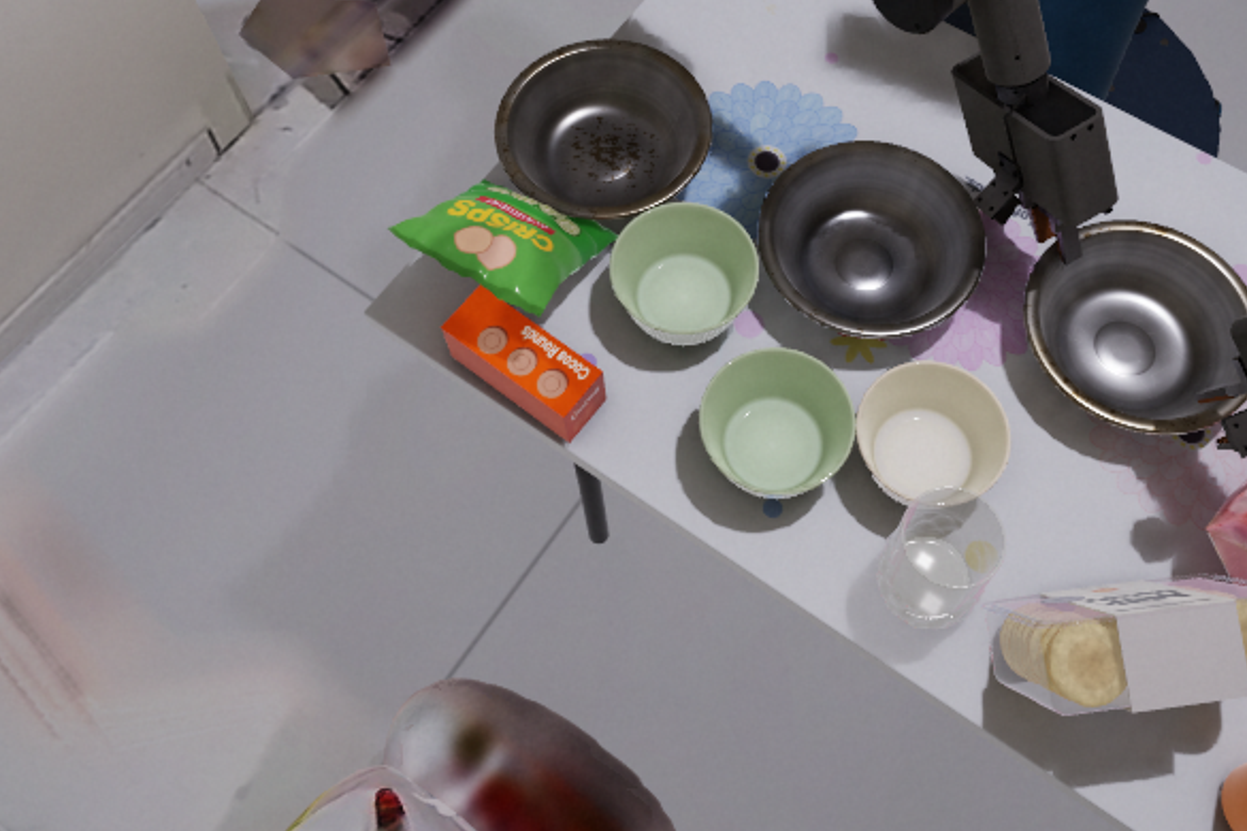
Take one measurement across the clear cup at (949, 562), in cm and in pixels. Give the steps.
Physical size ≈ 6.9 cm
Edge pixels: (895, 528), (984, 585)
Apparent size = √((984 - 895)² + (585 - 528)²) = 106 px
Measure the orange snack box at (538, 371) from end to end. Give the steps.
Physical size ≈ 13.6 cm
Edge pixels: (455, 311), (594, 413)
Apparent size = √((594 - 455)² + (413 - 311)²) = 172 px
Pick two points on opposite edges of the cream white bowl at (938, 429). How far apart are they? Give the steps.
Physical size ≈ 11.3 cm
Edge pixels: (857, 439), (1007, 421)
Apparent size = √((1007 - 857)² + (439 - 421)²) = 151 px
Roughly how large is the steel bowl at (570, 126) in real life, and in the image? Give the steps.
Physical size ≈ 18.7 cm
Edge pixels: (495, 128), (713, 128)
Apparent size = 713 - 495 = 218 px
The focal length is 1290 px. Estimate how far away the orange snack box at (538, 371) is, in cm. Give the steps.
Distance = focal length · physical size / apparent size = 1290 · 13.6 / 172 = 102.0 cm
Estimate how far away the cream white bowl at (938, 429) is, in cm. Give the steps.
Distance = focal length · physical size / apparent size = 1290 · 11.3 / 151 = 96.5 cm
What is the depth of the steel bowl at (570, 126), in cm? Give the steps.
Distance = focal length · physical size / apparent size = 1290 · 18.7 / 218 = 110.7 cm
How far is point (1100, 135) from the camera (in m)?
0.905
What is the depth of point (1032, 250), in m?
1.100
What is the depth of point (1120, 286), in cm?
107.5
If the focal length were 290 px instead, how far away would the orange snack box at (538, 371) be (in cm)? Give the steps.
Distance = focal length · physical size / apparent size = 290 · 13.6 / 172 = 22.9 cm
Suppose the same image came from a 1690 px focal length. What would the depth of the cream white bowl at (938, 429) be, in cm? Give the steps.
Distance = focal length · physical size / apparent size = 1690 · 11.3 / 151 = 126.5 cm
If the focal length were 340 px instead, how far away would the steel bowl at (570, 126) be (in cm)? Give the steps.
Distance = focal length · physical size / apparent size = 340 · 18.7 / 218 = 29.2 cm
